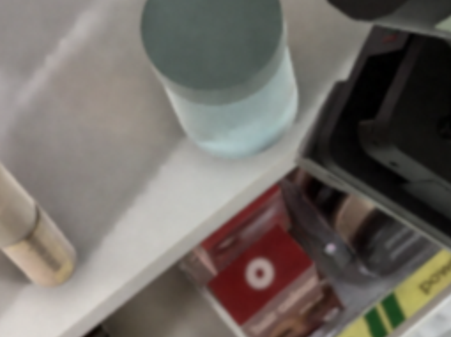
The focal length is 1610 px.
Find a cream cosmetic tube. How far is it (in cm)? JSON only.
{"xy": [46, 253], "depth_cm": 48.5}
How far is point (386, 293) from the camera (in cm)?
86.4
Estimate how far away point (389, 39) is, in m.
0.35
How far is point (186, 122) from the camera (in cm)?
50.8
